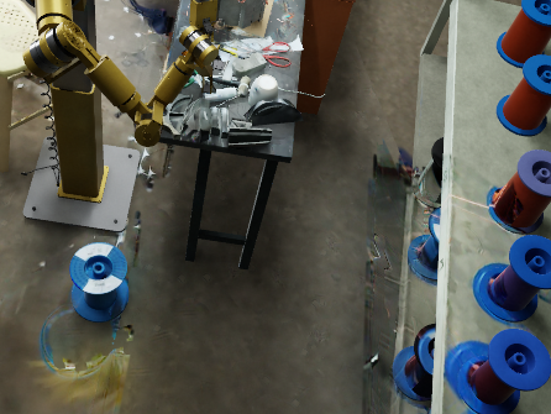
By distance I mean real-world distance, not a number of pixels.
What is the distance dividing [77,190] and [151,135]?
1.318 m

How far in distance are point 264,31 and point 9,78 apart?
104.2cm

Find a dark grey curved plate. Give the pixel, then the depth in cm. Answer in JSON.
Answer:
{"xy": [282, 113], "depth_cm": 277.5}

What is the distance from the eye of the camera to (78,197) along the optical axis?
3529mm

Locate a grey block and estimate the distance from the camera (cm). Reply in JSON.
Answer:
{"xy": [237, 66], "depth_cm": 287.3}

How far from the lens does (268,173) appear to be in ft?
9.493

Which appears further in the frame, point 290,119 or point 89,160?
point 89,160

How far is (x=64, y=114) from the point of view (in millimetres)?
3059

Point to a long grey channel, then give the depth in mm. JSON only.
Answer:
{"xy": [253, 137], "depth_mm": 2721}

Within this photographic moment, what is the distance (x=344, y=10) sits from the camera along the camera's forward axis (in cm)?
345.3

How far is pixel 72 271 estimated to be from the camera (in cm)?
309.4

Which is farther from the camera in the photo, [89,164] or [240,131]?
[89,164]

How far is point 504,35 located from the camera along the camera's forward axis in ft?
12.485

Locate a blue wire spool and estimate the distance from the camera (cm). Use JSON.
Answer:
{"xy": [95, 281], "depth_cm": 308.8}

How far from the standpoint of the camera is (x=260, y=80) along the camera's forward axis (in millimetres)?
2753

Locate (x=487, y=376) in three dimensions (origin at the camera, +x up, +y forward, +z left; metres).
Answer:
(-0.574, 2.748, -0.717)

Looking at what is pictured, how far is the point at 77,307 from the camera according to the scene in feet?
10.782

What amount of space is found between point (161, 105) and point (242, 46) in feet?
2.278

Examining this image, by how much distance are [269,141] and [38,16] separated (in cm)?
87.7

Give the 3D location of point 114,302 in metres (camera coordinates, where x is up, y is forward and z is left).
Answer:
(-0.395, 3.321, 0.669)

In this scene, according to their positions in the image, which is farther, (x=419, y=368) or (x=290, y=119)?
(x=419, y=368)
